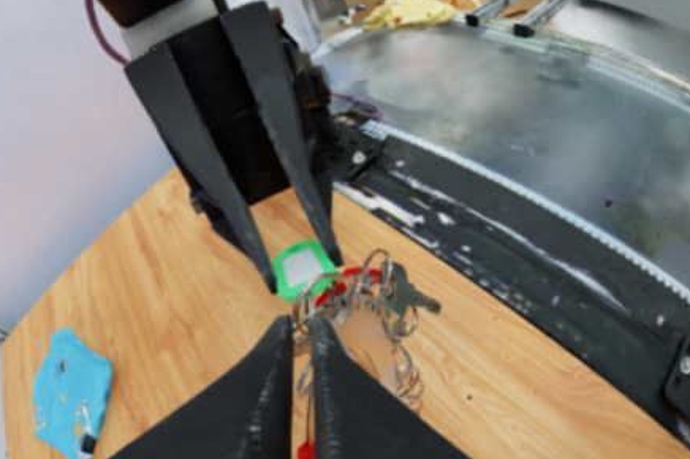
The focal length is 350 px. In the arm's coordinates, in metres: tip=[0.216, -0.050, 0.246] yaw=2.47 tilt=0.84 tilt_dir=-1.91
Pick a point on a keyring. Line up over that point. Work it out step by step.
Keyring: at (380, 352)
Spot straight below the gripper: (392, 426)
Gap right in the picture ~ 0.015 m (measured in the arm's xy plane; from this camera angle, the point appears left of the landing spot)
Gap up in the picture ~ 0.021 m
Picture right, in the arm's axes = (cos(yaw), sin(yaw)) = (cos(2.47), sin(2.47)) = (-0.783, 0.622)
Picture up, in the arm's axes = (-sin(yaw), cos(yaw)) = (-0.622, -0.783)
Move = gap right * picture right + gap up * picture up = 0.015 * (-0.783, 0.622) + 0.021 * (-0.622, -0.783) = (-0.025, -0.007) m
Target = tip + move = (0.216, -0.050) + (-0.025, -0.007) = (0.191, -0.057) m
Length of the move = sqrt((-0.025)**2 + (-0.007)**2) = 0.026 m
Lined up already (within 0.02 m)? 0.026 >= 0.02, so no
